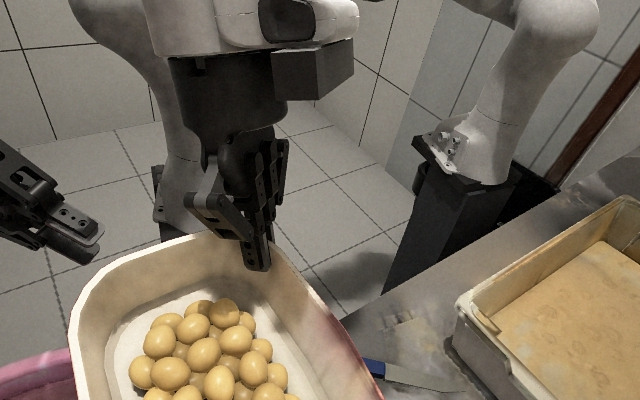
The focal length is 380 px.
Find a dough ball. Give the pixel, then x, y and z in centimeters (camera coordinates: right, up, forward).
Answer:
(175, 368), at (-9.8, -11.4, 25.6)

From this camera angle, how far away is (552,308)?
604mm

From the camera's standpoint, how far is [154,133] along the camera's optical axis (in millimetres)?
2046

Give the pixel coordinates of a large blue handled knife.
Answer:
[399,375]

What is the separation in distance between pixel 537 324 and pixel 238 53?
1.925 feet

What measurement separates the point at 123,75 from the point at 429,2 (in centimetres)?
147.6

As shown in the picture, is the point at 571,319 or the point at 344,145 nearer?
the point at 571,319

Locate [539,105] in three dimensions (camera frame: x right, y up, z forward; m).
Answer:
(0.787, 0.339, 1.356)

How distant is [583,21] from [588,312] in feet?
1.481

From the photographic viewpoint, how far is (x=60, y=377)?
0.327 metres

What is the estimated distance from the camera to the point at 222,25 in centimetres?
20.5

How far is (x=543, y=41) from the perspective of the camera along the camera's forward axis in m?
0.596

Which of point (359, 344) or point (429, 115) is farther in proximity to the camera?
point (429, 115)

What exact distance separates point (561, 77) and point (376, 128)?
949 millimetres

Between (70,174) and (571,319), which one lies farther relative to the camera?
(70,174)

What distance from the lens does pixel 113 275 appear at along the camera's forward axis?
0.871 ft

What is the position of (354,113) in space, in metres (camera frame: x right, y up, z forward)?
(0.200, 0.501, 2.188)

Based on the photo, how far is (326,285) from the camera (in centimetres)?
150.0

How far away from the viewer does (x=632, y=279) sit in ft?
2.224
